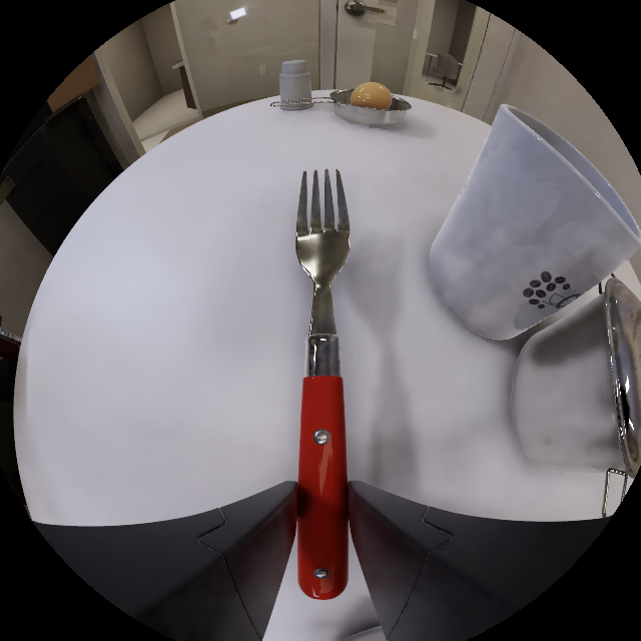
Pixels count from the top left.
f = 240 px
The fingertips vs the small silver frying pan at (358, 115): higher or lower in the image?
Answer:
lower
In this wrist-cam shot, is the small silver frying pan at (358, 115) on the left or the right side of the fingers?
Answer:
right
